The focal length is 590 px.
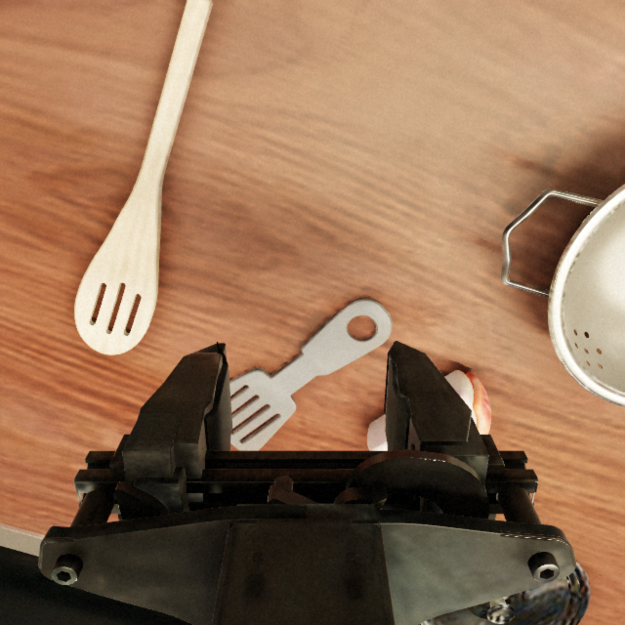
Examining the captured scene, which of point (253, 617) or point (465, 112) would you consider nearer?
point (253, 617)

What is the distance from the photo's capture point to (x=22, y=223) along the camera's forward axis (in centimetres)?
23.5

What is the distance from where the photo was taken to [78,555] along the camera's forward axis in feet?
0.362

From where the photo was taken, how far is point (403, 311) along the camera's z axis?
9.82 inches

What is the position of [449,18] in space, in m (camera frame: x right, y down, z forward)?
(0.047, -0.100, 0.200)

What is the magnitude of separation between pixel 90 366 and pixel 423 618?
0.638ft

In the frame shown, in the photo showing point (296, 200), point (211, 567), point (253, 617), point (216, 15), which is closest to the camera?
point (253, 617)

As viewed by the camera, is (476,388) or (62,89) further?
(476,388)

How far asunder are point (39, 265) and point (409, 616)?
0.654ft

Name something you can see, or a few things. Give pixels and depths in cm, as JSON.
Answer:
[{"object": "wooden slotted spatula", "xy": [140, 243], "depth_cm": 23.1}, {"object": "gray slotted spatula", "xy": [337, 346], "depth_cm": 25.3}, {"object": "silver colander", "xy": [593, 295], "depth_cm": 23.1}]

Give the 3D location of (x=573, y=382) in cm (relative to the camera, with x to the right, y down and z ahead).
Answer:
(11.7, 3.1, 26.4)

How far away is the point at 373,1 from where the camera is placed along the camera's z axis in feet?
0.652

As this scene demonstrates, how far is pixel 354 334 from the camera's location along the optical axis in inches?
10.03

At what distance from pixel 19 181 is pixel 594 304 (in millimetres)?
229

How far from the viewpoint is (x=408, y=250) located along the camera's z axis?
0.779 feet

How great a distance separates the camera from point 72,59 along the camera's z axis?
0.208 metres

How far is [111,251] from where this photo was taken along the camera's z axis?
233 mm
